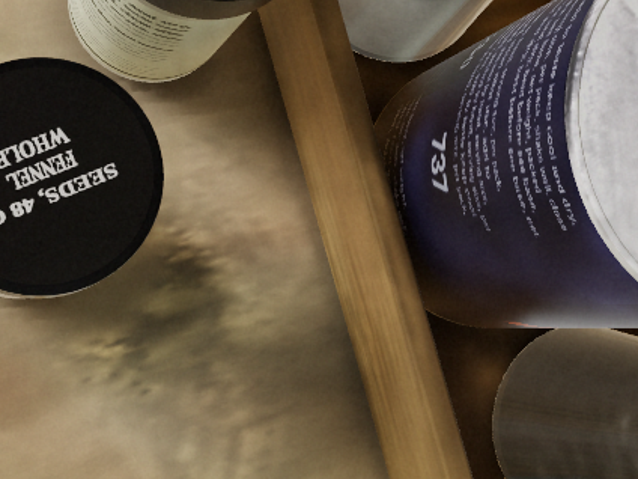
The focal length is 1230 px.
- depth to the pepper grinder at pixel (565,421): 34.1 cm
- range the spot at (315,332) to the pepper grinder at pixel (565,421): 8.0 cm
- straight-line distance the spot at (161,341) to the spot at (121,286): 2.0 cm
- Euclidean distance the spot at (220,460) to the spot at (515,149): 14.9 cm
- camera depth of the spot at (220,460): 36.4 cm
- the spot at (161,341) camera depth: 36.1 cm
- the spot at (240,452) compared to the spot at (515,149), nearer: The spot at (515,149)
